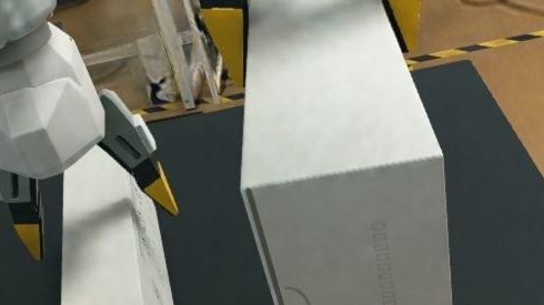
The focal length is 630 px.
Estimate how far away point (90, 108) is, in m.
0.433
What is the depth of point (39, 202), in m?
0.528
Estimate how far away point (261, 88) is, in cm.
24.1
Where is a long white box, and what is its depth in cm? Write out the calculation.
Position in the image: (332, 217)
Edge pixels: (241, 177), (443, 165)
Size in the image = √((443 - 241)² + (177 - 165)²) = 202 px
Physical size ≈ 6.0 cm
Distance = focal length × physical size / size in the image = 630 × 6.0 / 202 = 18.7 cm
